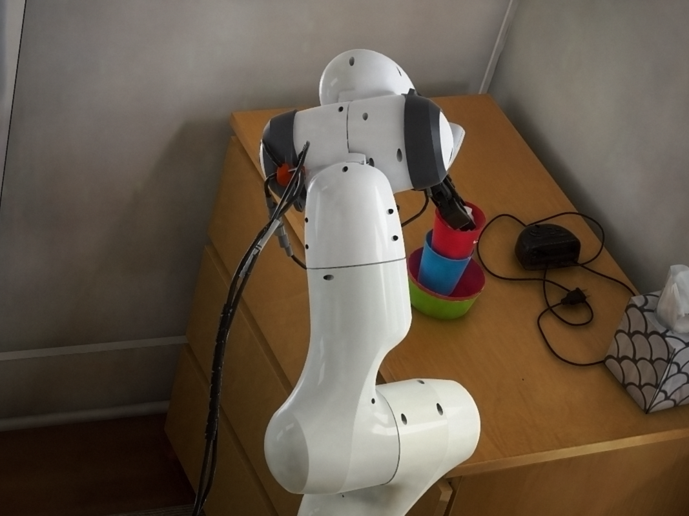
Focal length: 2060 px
What depth does the camera see the patterned tissue box near 645,351 at? Tell me briefly.
Answer:
Maybe 2.95 metres.
I want to know how far the black cable near 573,297 is from the camera. Tell me briefly.
Answer:
3.11 metres.
Do you think the point at 352,357 or the green bowl near 459,309 is closer to the camera? Tell me briefly.
Answer:
The point at 352,357 is closer.
Tell me how far into the scene the point at 150,274 sits, measured from the camera. Tell me briefly.
Answer:
The depth is 3.62 metres.
